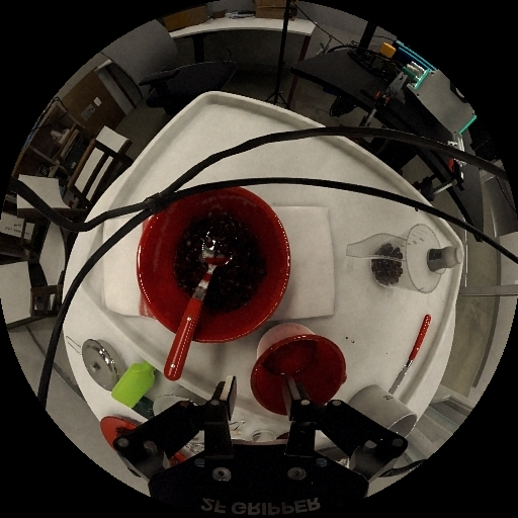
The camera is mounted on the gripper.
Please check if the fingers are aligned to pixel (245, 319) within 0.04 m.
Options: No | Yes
No
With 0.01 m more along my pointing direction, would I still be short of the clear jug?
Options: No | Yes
Yes
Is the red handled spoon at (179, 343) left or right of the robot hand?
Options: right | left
left
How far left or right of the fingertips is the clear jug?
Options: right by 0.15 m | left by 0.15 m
right by 0.15 m
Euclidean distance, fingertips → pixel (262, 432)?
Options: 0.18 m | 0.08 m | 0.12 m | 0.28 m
0.18 m
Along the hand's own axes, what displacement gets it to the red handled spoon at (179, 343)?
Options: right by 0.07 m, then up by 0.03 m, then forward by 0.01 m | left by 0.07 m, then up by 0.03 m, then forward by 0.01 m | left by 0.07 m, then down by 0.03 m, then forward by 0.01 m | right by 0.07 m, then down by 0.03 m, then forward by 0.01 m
left by 0.07 m, then up by 0.03 m, then forward by 0.01 m
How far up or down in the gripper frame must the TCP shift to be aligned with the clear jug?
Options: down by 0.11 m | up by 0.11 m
up by 0.11 m
